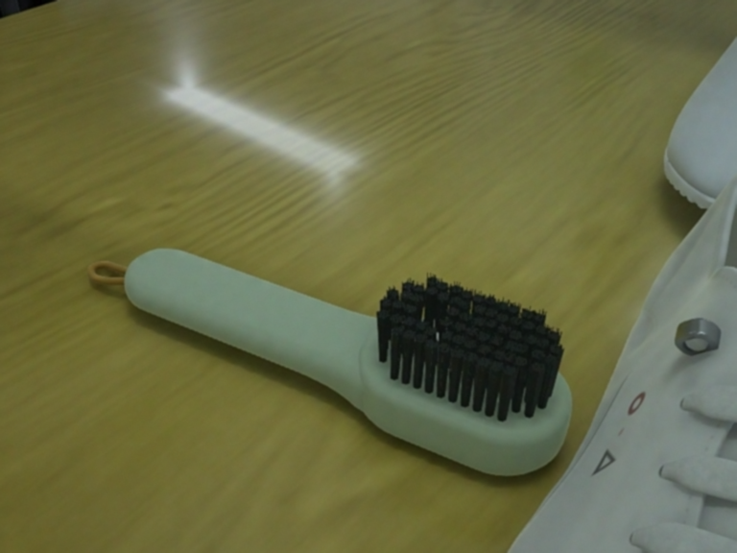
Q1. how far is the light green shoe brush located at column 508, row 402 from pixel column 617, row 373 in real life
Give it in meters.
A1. 0.033 m

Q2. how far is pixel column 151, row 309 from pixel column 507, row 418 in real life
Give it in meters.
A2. 0.129 m

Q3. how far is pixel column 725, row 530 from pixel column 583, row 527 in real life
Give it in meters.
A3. 0.034 m

